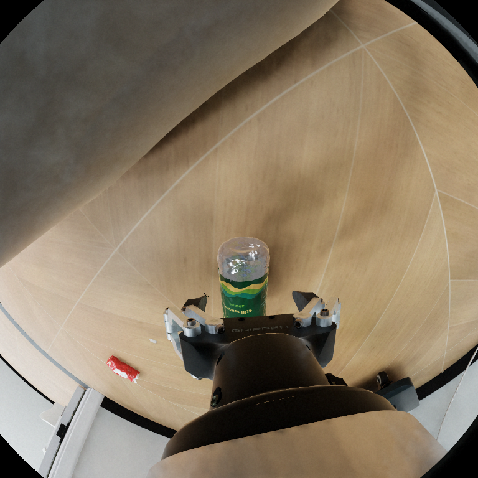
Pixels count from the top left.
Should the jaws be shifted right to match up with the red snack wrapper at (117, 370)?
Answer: nope
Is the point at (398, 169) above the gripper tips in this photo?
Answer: Yep.
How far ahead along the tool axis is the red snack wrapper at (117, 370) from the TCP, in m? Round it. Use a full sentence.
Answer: Depth-wise, along the approach, the red snack wrapper at (117, 370) lies in front of the fingers by 0.16m.
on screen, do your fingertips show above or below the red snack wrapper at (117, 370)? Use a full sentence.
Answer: The fingertips appear above the red snack wrapper at (117, 370) in the shot.
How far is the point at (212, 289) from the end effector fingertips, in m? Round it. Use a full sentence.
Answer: The point at (212, 289) is located 0.07m from the end effector's fingertips.
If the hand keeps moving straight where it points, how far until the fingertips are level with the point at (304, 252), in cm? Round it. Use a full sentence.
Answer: The fingertips would draw even with the point at (304, 252) after a forward move of 2cm.
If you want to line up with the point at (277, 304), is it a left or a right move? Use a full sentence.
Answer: With the gripper as reference, the point at (277, 304) sits to the right.
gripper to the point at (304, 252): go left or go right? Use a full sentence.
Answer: The lateral correction needed for the point at (304, 252) is to the right.
